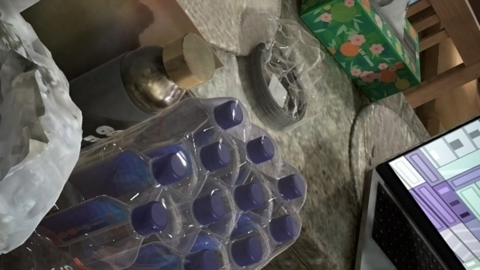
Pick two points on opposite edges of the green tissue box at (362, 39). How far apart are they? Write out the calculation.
True size ≈ 10.8 cm
Endpoints: (337, 61), (389, 18)
Apparent size = sqrt((389 - 337)^2 + (61 - 18)^2) = 67 px
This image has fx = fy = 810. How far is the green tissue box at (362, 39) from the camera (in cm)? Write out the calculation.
Distance from the camera = focal length * true size / apparent size = 810 * 10.8 / 67 = 130.6 cm
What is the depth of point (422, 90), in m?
1.863
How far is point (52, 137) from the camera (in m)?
0.623
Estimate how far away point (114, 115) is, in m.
0.771
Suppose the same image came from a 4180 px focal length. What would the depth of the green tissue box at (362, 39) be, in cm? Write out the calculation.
Distance from the camera = focal length * true size / apparent size = 4180 * 10.8 / 67 = 673.8 cm
